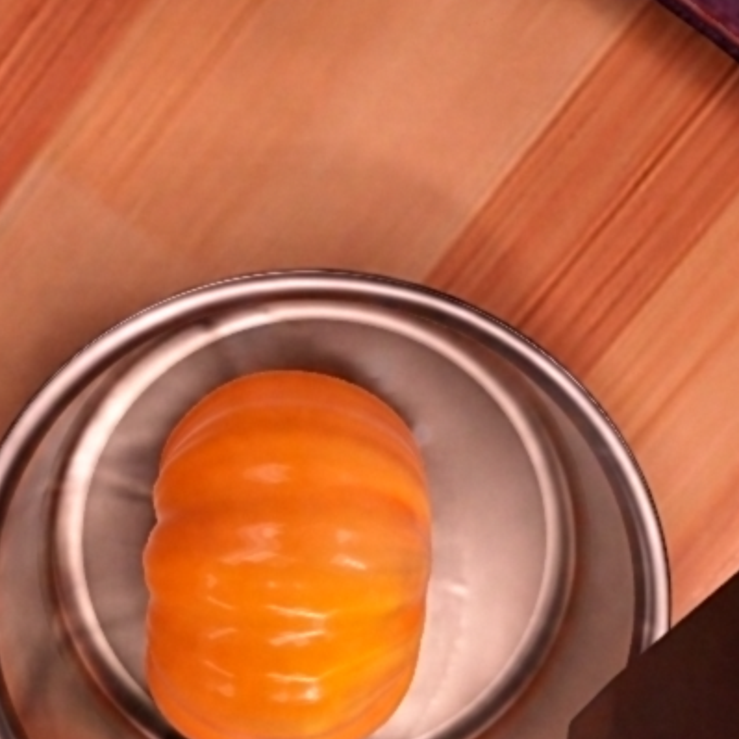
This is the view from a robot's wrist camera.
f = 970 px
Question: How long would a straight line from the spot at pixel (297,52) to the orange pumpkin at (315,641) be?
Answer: 87 mm

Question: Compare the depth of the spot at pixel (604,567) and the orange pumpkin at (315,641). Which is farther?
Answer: The spot at pixel (604,567)

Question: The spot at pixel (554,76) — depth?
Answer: 151 mm

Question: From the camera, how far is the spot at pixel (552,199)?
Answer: 155 mm

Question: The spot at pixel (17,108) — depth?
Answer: 147 mm

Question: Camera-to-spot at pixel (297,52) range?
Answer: 148 mm

